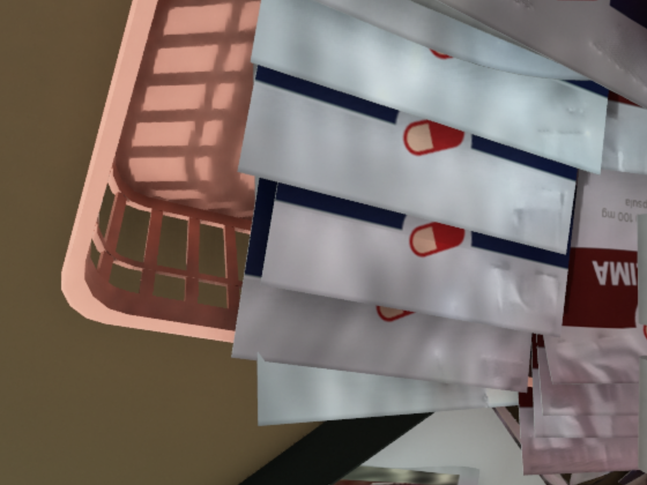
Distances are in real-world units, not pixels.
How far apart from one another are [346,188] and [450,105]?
0.027m

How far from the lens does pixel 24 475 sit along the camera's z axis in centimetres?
22.4

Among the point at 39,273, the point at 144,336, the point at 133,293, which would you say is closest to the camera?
the point at 133,293

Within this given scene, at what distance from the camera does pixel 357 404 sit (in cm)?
16.1

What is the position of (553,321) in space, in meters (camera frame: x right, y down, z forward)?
(0.062, 0.021, 0.175)

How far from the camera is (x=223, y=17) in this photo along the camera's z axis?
0.161m

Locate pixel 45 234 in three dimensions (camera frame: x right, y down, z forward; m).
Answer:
(-0.076, -0.002, 0.181)

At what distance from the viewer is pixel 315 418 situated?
0.506ft

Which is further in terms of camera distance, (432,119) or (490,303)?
(490,303)

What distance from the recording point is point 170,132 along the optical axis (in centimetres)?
17.3

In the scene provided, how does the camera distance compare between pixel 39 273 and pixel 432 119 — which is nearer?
pixel 432 119

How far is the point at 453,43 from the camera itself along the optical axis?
12.8 cm

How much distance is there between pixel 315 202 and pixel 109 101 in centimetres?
5.0

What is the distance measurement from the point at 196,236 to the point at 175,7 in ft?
0.187

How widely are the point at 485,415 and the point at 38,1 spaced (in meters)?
0.216

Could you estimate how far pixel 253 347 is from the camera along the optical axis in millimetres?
149

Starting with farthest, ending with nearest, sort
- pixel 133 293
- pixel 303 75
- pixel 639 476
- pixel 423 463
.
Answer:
1. pixel 639 476
2. pixel 423 463
3. pixel 133 293
4. pixel 303 75

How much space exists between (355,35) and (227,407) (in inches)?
5.85

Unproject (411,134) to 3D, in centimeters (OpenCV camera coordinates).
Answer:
(2.0, -2.4, 14.5)

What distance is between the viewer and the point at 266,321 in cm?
15.1

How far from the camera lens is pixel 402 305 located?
0.156 meters

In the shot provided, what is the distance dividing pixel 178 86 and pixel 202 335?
0.210 ft

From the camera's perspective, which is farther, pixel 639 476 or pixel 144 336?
pixel 639 476
